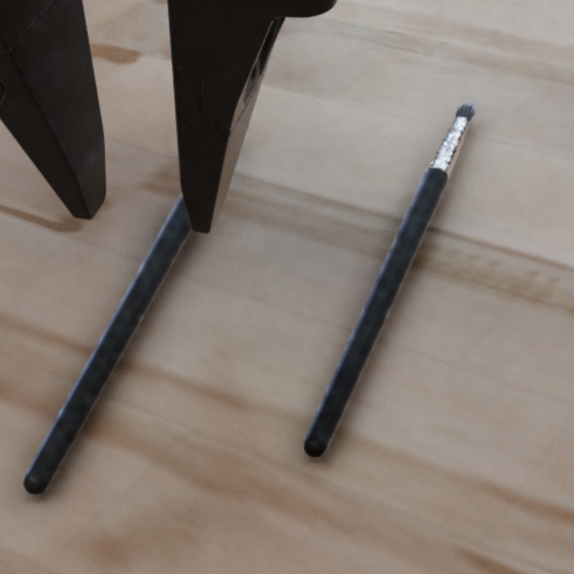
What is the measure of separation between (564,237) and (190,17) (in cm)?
11.9

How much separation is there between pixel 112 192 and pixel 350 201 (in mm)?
60

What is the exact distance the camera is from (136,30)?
17.79 inches

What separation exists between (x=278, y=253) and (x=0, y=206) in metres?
0.074

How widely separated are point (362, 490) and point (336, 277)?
70 millimetres

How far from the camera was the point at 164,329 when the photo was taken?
1.060 feet

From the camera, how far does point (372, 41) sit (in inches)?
17.20

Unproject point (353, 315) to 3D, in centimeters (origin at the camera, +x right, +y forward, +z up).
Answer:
(1.4, 32.4, -0.6)

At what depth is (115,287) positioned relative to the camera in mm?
337

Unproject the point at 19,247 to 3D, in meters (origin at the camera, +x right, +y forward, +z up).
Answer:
(-0.064, 0.353, 0.009)

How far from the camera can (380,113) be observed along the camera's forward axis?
0.400 metres

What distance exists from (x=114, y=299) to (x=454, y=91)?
126 mm

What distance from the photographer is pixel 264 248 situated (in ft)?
1.141

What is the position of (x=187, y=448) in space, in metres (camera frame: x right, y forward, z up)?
(-0.019, 0.291, -0.031)

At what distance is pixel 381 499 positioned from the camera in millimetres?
276

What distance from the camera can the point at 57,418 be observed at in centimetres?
29.1

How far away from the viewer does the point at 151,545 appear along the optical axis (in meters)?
0.269

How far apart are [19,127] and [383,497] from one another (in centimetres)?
10.5
